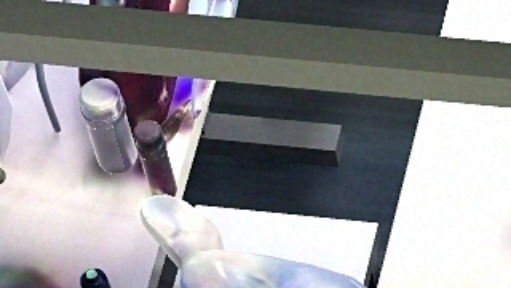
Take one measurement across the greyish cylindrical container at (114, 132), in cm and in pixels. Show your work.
True size ≈ 5.1 cm
Edges: (89, 132), (127, 119)
Apparent size = √((127 - 89)² + (132 - 119)²) = 40 px
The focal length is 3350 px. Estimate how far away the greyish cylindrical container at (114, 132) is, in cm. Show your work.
Depth = focal length × true size / apparent size = 3350 × 5.1 / 40 = 427.1 cm
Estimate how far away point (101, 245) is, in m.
4.326
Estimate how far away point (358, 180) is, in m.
5.288
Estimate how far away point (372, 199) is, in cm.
526.5
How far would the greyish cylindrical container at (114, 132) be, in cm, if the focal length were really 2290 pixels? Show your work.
Depth = focal length × true size / apparent size = 2290 × 5.1 / 40 = 292.0 cm
